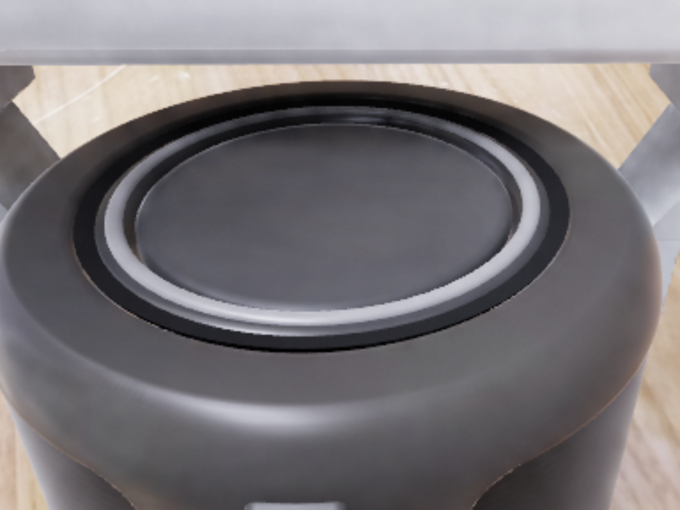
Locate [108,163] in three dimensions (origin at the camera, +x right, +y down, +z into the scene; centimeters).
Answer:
(-2.9, -1.2, 9.4)

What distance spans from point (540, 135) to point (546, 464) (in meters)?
0.048

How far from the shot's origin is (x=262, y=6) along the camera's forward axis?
0.080 meters

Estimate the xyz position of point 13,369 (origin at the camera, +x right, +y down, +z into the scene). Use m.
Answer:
(-0.029, 0.010, 0.067)

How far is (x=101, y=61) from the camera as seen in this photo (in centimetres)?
8.7

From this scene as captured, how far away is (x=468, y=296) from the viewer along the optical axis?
6.9cm

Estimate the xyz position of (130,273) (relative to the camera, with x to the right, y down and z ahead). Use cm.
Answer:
(-2.1, 0.2, 7.4)

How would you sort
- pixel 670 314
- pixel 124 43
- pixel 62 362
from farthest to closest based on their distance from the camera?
1. pixel 670 314
2. pixel 124 43
3. pixel 62 362

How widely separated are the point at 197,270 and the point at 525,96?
0.247m

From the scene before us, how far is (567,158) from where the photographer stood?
0.090 metres

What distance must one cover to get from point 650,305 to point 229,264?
4.3cm

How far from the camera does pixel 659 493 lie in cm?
21.2

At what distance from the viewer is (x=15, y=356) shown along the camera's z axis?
6.7 centimetres

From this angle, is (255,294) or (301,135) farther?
(301,135)

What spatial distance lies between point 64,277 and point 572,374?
49mm

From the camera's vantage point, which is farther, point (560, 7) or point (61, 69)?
point (61, 69)

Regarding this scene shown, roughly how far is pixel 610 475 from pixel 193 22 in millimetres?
68

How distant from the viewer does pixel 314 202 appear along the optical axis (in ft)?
0.281

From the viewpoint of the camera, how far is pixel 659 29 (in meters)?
0.079

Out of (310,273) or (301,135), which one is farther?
(301,135)

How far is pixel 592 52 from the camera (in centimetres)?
8.2

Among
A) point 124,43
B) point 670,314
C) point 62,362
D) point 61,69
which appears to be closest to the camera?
point 62,362
